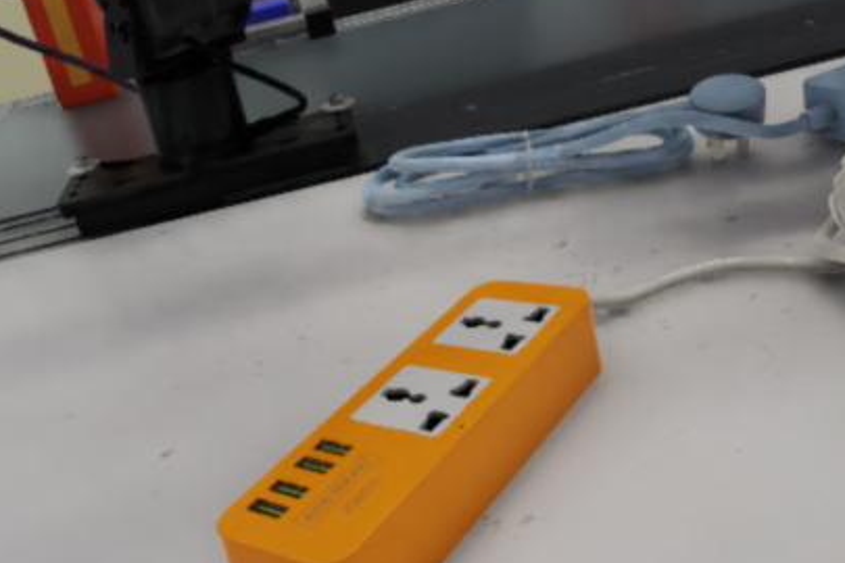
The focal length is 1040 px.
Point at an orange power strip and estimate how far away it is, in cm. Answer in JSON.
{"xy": [314, 524], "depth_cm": 29.0}
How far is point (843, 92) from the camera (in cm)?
51.5
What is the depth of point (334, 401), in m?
0.412
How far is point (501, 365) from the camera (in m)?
0.345
